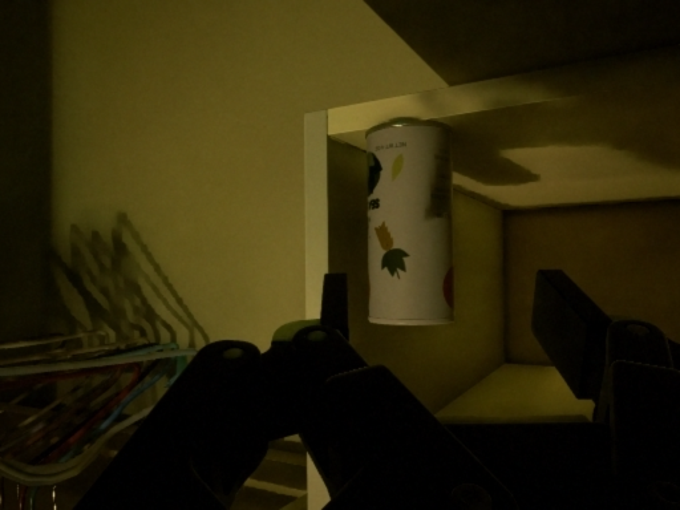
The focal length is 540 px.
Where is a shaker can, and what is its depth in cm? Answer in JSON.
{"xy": [411, 158], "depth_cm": 23.5}
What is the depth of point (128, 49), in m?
0.916
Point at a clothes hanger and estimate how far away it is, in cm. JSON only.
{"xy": [93, 371], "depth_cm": 73.1}
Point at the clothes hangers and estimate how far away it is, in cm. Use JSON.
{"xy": [80, 462], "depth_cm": 66.6}
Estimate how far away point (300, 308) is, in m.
0.748
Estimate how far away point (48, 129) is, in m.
1.019
